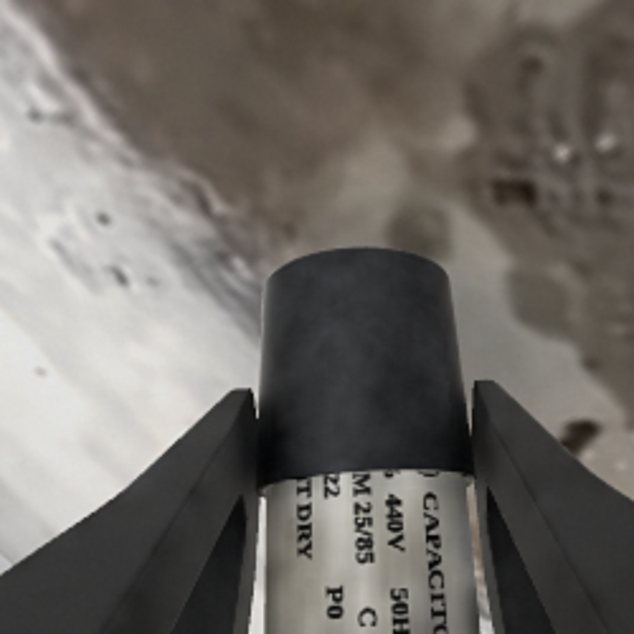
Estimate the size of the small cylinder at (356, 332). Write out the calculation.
Physical size ≈ 2.9 cm
Endpoints: (351, 248), (365, 471)
Size in pixels = √((365 - 351)² + (471 - 248)²) = 223 px
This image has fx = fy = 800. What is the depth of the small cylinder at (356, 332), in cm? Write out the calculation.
Distance from the camera = focal length · physical size / size in pixels = 800 · 2.9 / 223 = 10.4 cm
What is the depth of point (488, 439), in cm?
9.7
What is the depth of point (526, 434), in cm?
9.0
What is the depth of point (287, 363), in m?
0.103
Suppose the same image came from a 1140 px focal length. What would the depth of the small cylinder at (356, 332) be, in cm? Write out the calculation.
Distance from the camera = focal length · physical size / size in pixels = 1140 · 2.9 / 223 = 14.8 cm
